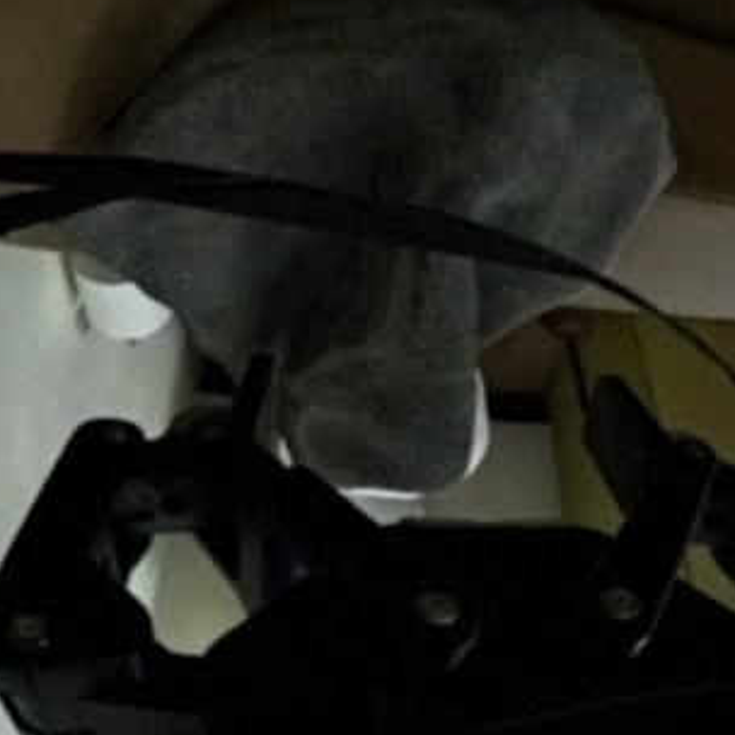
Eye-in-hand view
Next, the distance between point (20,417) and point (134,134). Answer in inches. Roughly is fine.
19 in.
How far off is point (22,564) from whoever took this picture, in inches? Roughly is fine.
3 in.
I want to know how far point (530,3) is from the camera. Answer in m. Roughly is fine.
0.19 m.
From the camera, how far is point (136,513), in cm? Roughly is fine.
11 cm.
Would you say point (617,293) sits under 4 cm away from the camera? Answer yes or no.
No.
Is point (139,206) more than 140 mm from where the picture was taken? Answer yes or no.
Yes.
